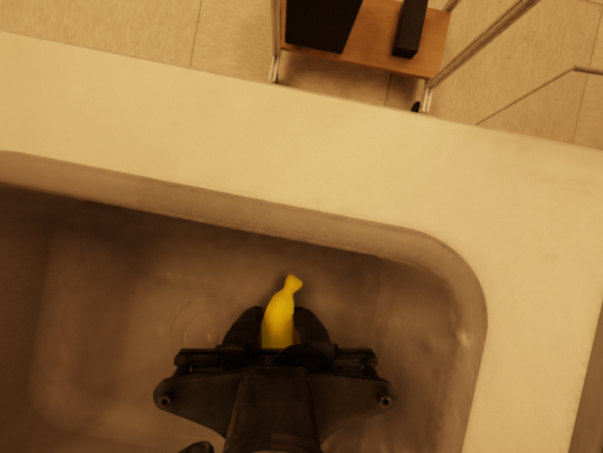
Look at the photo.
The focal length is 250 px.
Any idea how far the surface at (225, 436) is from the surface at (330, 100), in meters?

0.147 m

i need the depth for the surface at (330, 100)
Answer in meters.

0.105 m

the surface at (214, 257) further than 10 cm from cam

yes

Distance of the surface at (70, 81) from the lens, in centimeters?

9.4 cm

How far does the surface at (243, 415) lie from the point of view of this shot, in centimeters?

8.0 cm

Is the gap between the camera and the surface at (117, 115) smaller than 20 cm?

yes

